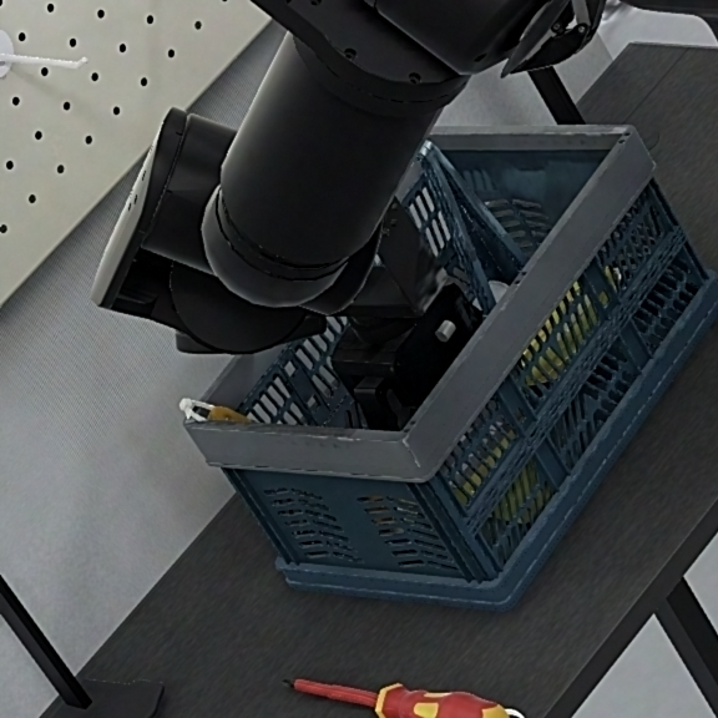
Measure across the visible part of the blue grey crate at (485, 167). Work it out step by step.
True span ≈ 36.5 cm
Edges: (286, 581), (653, 161)
Span in pixels = sqrt((653 - 286)^2 + (581 - 161)^2) = 558 px
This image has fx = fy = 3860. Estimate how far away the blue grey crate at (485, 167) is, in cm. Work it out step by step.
Distance = focal length * true span / span in pixels = 3860 * 36.5 / 558 = 252.5 cm
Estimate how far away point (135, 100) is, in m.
2.53
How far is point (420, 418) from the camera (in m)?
2.36
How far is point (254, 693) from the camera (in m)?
2.49
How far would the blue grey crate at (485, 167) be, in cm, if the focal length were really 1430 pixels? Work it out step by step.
Distance = focal length * true span / span in pixels = 1430 * 36.5 / 558 = 93.5 cm
